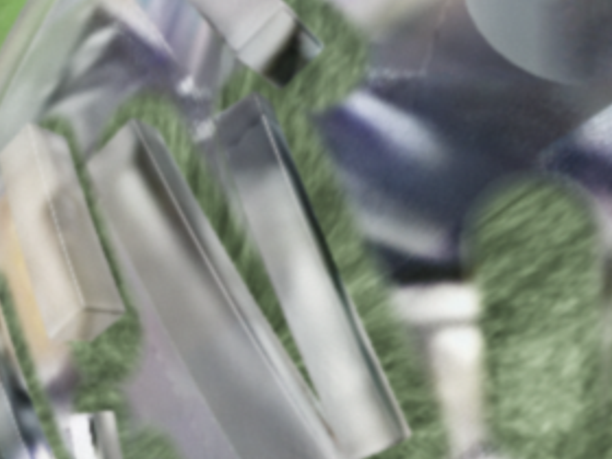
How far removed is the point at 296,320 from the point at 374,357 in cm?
1.8

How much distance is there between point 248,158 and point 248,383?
4.8 cm

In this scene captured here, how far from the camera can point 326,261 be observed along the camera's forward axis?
0.125 metres

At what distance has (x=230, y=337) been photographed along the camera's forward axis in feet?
0.413

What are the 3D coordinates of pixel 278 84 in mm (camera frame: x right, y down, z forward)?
(-7, -34, 141)

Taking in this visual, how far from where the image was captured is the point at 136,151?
146mm

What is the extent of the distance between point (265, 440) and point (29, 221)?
0.085m

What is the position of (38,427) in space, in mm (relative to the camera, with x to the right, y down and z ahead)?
(-79, 55, 160)

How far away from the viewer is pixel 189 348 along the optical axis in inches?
5.13

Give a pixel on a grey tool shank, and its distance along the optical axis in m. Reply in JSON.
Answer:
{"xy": [331, 320], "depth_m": 0.120}

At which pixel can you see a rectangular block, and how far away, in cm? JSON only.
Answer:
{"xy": [64, 230], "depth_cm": 14.9}

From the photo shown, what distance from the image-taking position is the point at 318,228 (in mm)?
131

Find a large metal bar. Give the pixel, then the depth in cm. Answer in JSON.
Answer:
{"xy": [267, 420], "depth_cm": 11.9}

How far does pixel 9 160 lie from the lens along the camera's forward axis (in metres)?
0.161

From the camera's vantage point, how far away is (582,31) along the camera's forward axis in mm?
96

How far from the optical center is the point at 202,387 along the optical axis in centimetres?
12.7
